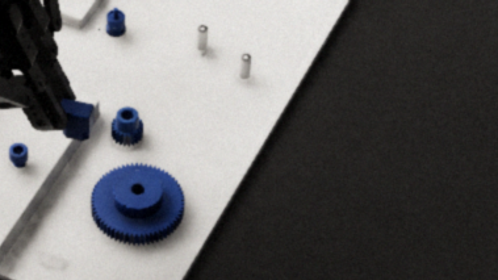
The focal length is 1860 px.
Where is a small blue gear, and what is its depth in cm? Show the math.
Position in the image: (126, 129)
Edges: (127, 106), (127, 144)
Apparent size = 144 - 106 = 38 px
True size ≈ 2.6 cm
Distance from the camera = focal length * true size / apparent size = 1860 * 2.6 / 38 = 127.3 cm
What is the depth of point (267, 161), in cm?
128.1
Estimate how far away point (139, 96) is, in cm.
130.2
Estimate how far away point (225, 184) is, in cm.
125.8
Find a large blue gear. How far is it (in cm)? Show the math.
Position in the image: (129, 213)
Edges: (90, 204), (183, 204)
Apparent size = 183 - 90 = 93 px
True size ≈ 6.1 cm
Distance from the camera = focal length * true size / apparent size = 1860 * 6.1 / 93 = 122.0 cm
